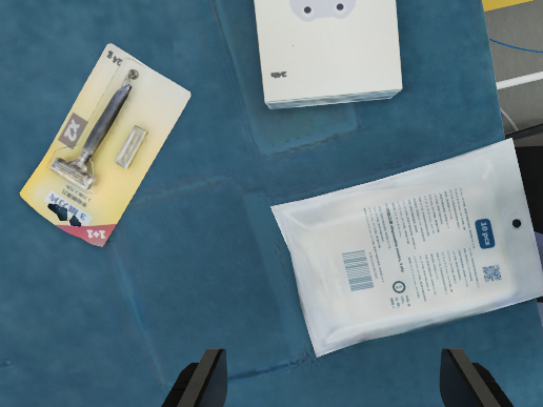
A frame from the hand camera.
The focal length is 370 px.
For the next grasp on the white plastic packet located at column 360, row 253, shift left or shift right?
right
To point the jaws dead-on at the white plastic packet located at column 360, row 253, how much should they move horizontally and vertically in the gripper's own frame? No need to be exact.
right 4 cm, then down 3 cm
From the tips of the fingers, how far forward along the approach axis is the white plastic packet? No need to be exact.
22 cm
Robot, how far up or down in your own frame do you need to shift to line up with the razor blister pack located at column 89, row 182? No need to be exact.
up 5 cm
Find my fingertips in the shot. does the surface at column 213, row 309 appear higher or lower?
higher
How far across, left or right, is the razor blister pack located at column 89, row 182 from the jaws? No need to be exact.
left 22 cm
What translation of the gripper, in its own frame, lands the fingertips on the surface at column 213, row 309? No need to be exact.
left 12 cm, then down 9 cm, then forward 22 cm
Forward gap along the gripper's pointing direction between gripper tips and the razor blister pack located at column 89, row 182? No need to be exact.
21 cm
